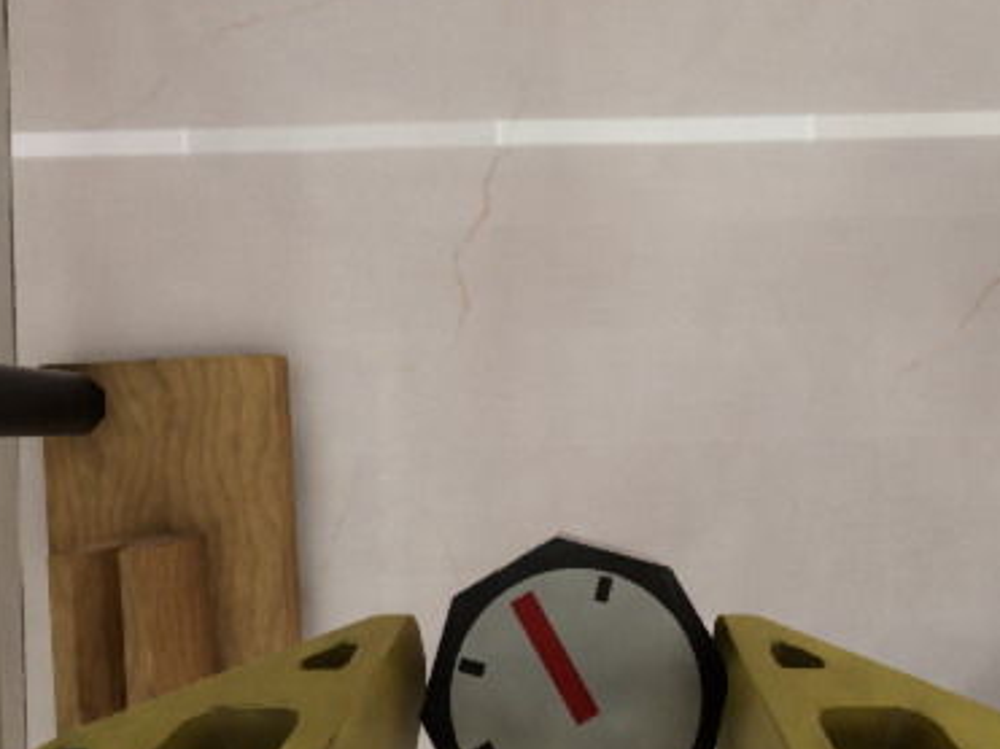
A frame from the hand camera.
Question: Left or right: which way must the jaws travel to line up with the rack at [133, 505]?
Answer: left

Question: how far do the fingers have to go forward to get to the rack
Measure in centimetres. No need to be exact. Just the number.
Answer: 14

